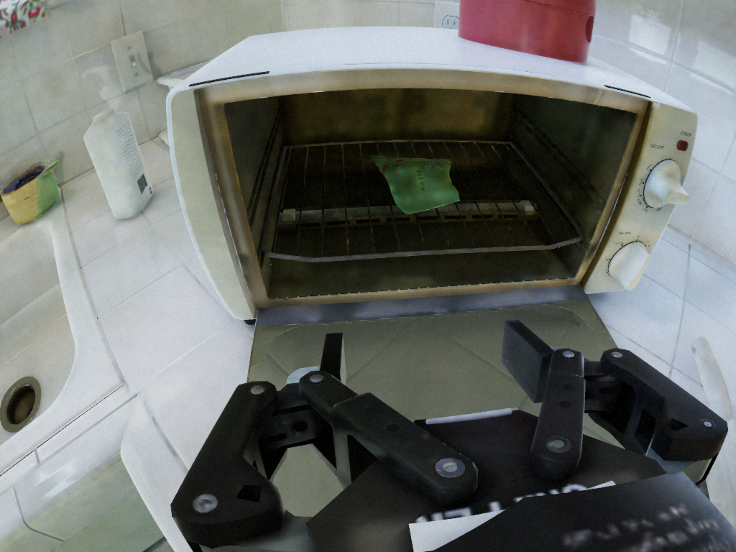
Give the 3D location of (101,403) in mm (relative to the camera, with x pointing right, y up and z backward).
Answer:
(-220, -105, -239)

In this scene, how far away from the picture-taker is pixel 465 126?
387 millimetres

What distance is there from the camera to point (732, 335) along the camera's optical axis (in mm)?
269

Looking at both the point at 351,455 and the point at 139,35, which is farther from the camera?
the point at 139,35

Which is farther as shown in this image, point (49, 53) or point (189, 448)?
point (49, 53)

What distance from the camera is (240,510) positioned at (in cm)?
6.0

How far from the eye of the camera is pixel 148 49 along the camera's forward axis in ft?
1.793

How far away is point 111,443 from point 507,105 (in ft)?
1.645

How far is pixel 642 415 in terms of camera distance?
9.0 centimetres

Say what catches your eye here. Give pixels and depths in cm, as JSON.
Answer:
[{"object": "green packet", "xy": [423, 181], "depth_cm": 28.9}, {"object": "oven rack", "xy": [443, 251], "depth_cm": 26.0}, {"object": "white bottle", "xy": [116, 148], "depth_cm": 37.2}]

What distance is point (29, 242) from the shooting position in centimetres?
45.7

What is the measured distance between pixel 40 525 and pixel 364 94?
50.0 centimetres

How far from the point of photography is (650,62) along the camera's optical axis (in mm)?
316

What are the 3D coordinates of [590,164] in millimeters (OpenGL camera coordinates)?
(179, 89, -252)

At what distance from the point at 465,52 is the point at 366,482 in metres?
0.236

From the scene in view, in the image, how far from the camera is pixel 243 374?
0.878 ft

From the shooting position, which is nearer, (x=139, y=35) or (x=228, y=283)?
(x=228, y=283)

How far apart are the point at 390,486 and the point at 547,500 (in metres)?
0.043
